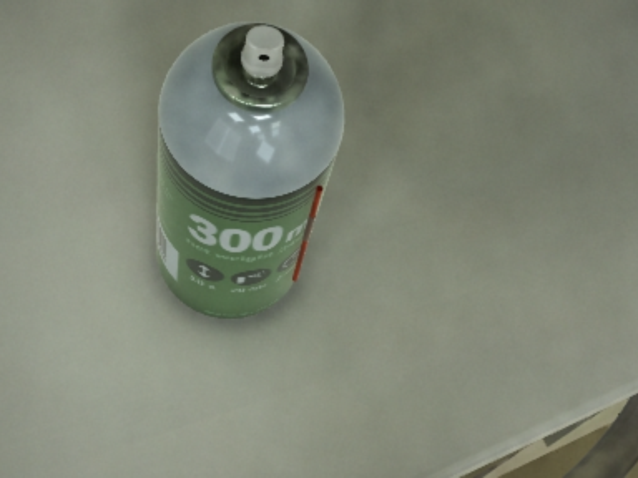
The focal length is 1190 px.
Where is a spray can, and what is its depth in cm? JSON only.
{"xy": [256, 143], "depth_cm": 39.4}
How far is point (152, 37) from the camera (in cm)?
58.5
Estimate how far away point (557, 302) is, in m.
0.573
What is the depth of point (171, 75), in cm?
40.9
